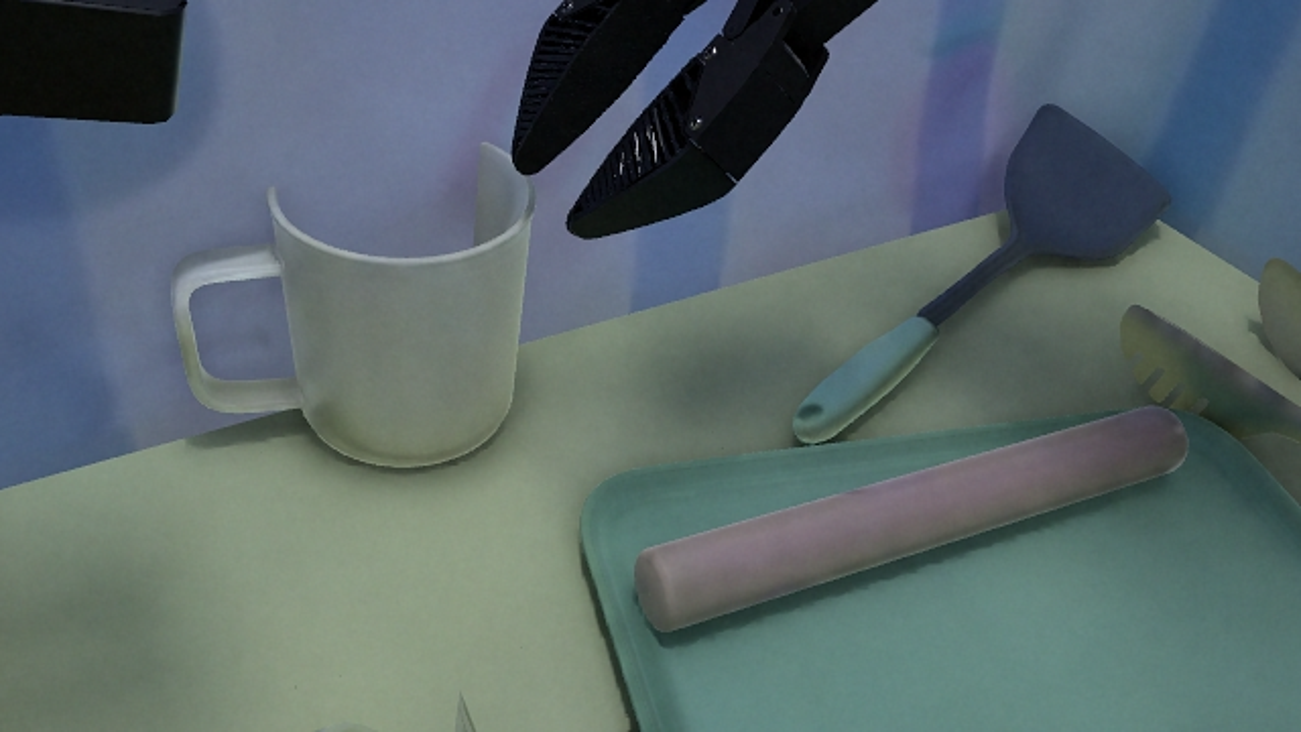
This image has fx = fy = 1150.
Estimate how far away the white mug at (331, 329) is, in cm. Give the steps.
Physical span: about 12.9 cm
Opposite edges: (183, 361), (524, 289)
Span in the image = sqrt((524 - 183)^2 + (361 - 289)^2) = 349 px
Distance from the camera = focal length * physical span / span in the image = 1150 * 12.9 / 349 = 42.5 cm
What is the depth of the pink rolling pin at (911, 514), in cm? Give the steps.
Physical span: about 3.0 cm
Opposite edges: (900, 475), (922, 550)
Span in the image = sqrt((922 - 900)^2 + (550 - 475)^2) = 78 px
Distance from the camera = focal length * physical span / span in the image = 1150 * 3.0 / 78 = 44.2 cm
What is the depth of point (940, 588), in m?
0.448
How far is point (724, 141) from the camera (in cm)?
35.4
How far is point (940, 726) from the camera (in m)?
0.399
